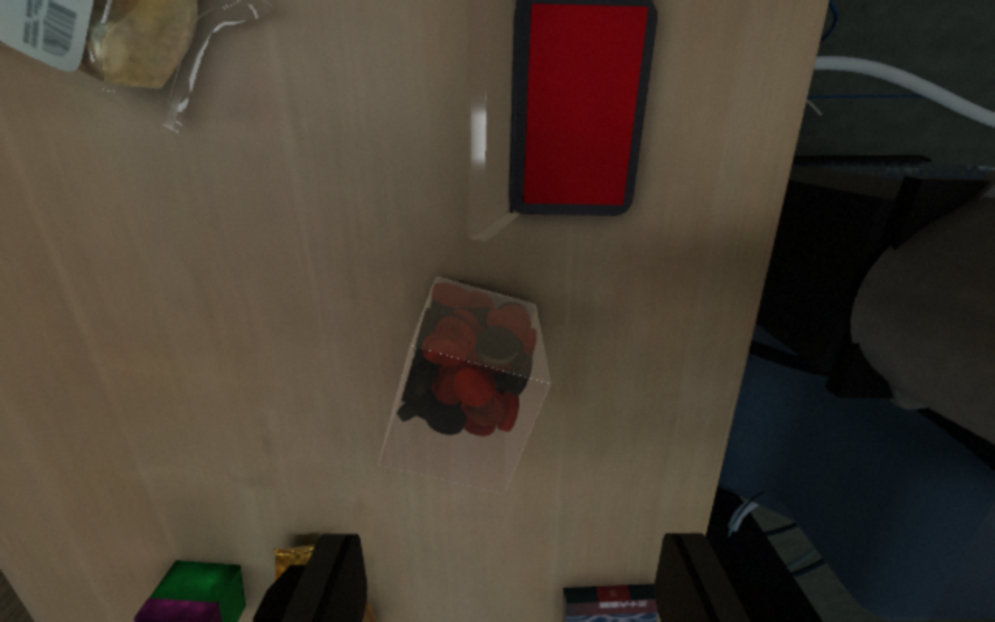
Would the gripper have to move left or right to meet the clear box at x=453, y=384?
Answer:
For the clear box at x=453, y=384, it's left.
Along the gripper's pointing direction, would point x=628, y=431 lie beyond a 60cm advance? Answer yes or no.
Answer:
No.
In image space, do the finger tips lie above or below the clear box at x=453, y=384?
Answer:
The finger tips appear below the clear box at x=453, y=384 in the photo.
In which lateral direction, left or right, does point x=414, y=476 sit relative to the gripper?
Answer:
From what I can see, left.
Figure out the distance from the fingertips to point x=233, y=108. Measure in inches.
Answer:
Estimated at 12.3in.
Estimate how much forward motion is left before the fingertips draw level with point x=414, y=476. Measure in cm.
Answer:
That'd be 24.9cm.
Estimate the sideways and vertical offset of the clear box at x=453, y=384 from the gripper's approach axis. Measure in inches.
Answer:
Shift 1.1in to the left and 1.7in down.
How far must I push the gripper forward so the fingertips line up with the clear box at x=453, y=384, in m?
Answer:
About 0.140m.
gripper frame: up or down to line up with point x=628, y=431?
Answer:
You'd move down.
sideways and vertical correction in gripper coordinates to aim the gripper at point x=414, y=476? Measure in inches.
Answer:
The gripper should go 3.1in to the left and 8.1in down.
